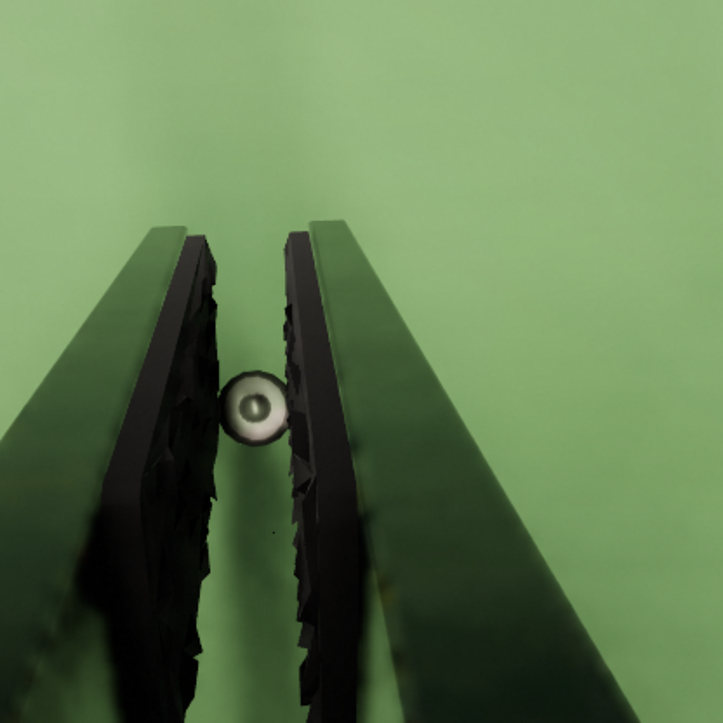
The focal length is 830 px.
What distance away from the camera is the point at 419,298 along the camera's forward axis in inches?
5.71

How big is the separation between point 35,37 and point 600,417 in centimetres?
11.9

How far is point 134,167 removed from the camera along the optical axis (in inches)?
5.63

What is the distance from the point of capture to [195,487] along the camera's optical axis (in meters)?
0.063

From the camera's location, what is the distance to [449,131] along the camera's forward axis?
149 mm

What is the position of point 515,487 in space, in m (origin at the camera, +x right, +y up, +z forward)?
(0.025, -0.021, 0.143)

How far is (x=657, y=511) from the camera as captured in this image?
14.5 centimetres

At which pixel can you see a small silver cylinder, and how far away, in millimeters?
[254,412], 93 millimeters

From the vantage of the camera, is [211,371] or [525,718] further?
[211,371]

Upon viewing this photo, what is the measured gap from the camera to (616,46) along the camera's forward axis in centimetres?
15.4

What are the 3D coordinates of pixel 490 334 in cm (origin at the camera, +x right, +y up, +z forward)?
(2.1, 0.5, 14.6)

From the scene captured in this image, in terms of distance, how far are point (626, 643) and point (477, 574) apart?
0.392 ft

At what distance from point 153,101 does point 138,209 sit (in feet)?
0.065

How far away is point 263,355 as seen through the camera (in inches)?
5.56

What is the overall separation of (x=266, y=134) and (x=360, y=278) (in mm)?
85

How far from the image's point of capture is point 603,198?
150 mm
